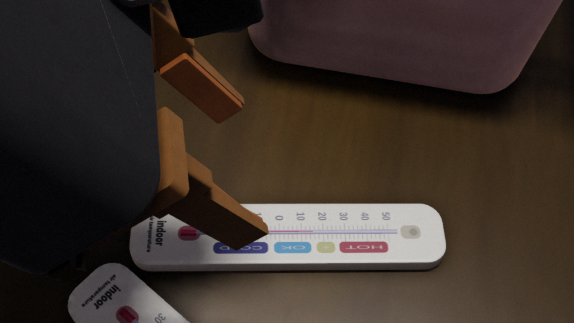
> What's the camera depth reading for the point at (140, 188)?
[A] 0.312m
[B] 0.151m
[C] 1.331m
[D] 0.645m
B
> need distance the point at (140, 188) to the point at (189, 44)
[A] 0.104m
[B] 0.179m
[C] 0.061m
A
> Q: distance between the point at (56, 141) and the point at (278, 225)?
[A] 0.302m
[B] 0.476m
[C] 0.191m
C
